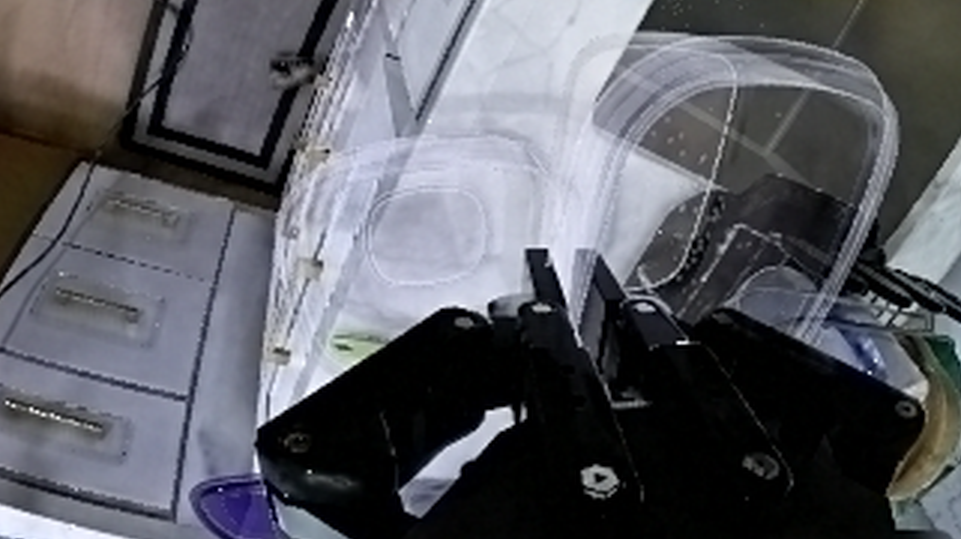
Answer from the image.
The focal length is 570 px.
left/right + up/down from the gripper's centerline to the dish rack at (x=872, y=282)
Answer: Right: 0.209 meters and down: 0.044 meters
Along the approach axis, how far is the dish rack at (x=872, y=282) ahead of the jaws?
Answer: 0.079 meters
